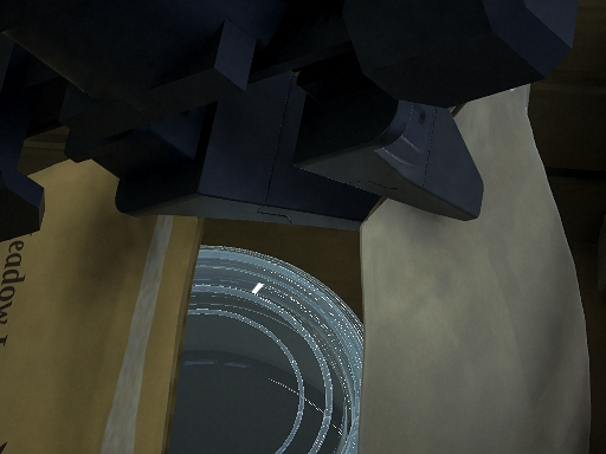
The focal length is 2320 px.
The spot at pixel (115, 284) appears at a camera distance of 594 mm.
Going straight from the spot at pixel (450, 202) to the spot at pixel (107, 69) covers 101 mm.
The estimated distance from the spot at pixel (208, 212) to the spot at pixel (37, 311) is 79 mm.
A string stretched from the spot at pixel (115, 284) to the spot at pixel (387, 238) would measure 81 mm.
